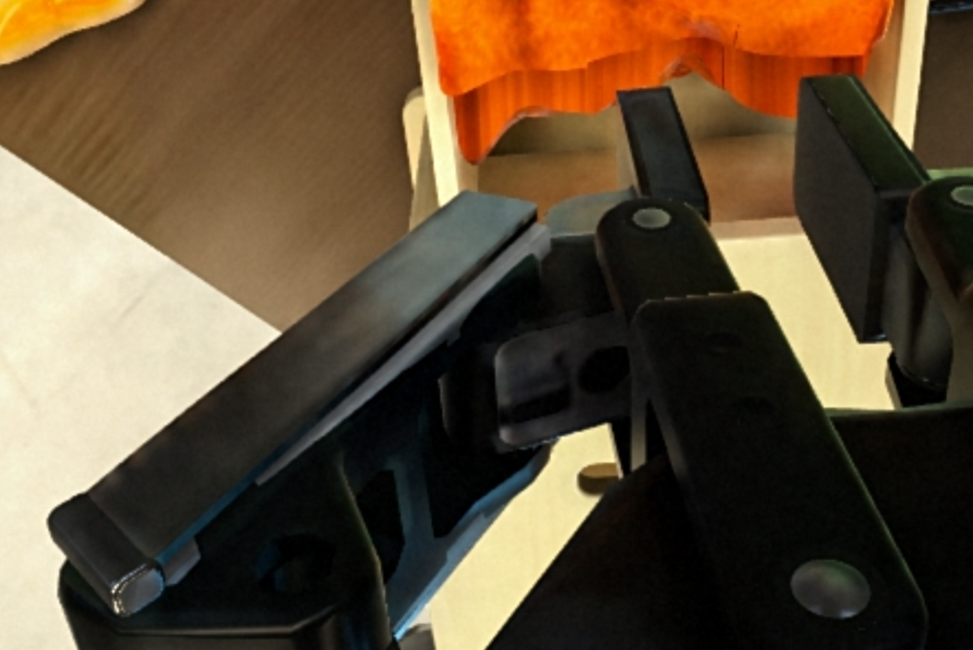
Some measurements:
Laterally, point [82, 188] lies away from the gripper tips by 17.3 centimetres left.
By my estimate, point [82, 188] is 39.4 centimetres from the camera.
